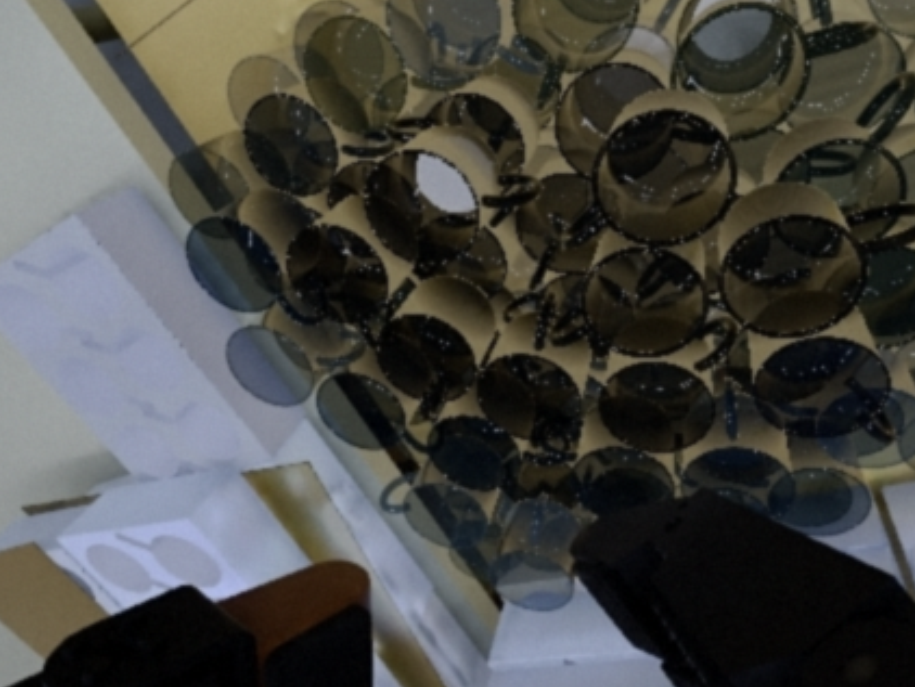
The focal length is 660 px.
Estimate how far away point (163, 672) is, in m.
0.097
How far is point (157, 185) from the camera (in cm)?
45.8
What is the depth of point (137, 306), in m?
0.445
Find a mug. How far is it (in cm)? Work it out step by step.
Pixel: (443, 506)
Edges: (392, 480), (487, 526)
Apparent span = sqrt((487 - 392)**2 + (526 - 480)**2) = 106 px
True span ~ 7.1 cm
Distance from the camera = focal length * true span / apparent span = 660 * 7.1 / 106 = 44.2 cm
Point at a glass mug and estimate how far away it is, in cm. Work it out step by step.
Pixel: (755, 37)
Edges: (724, 0), (806, 90)
Apparent span = sqrt((806 - 724)**2 + (90 - 0)**2) = 122 px
True span ~ 5.4 cm
Distance from the camera = focal length * true span / apparent span = 660 * 5.4 / 122 = 29.2 cm
